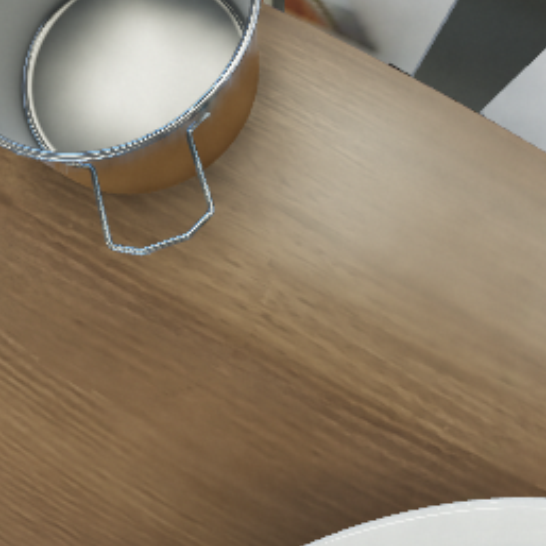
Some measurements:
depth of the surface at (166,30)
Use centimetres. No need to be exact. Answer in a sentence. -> The surface at (166,30) sits 23cm from the camera.
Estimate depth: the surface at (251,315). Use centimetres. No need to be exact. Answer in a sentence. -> Relative to the camera, the surface at (251,315) sits at a depth of 22cm.
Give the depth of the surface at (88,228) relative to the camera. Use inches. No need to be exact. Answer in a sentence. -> In camera coordinates, the surface at (88,228) has a depth of 9in.
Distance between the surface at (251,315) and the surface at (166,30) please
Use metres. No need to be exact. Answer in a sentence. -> Taking depth into account, the surface at (251,315) and the surface at (166,30) are 0.11m apart.
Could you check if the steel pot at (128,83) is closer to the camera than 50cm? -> yes
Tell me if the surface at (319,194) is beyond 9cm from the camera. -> yes
